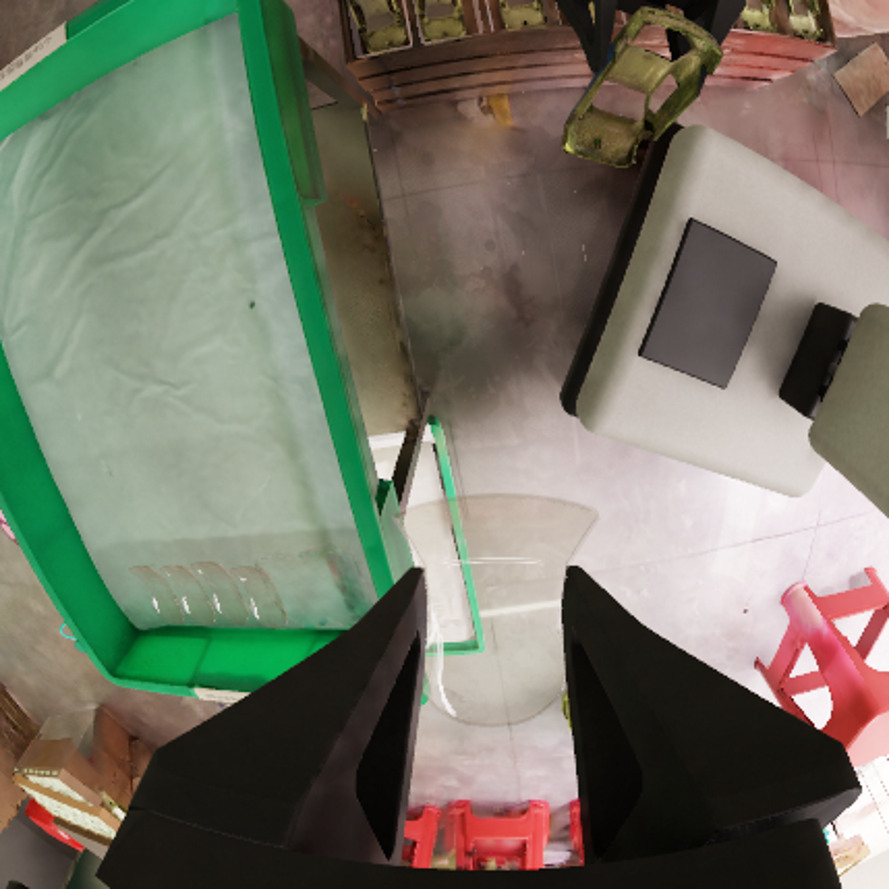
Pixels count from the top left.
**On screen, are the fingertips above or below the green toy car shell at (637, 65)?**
Below

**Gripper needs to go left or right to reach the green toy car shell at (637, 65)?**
Right

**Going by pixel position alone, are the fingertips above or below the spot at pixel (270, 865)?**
Above

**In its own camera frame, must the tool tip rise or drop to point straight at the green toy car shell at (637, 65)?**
Up

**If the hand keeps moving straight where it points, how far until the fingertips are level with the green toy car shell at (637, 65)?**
20.9 cm

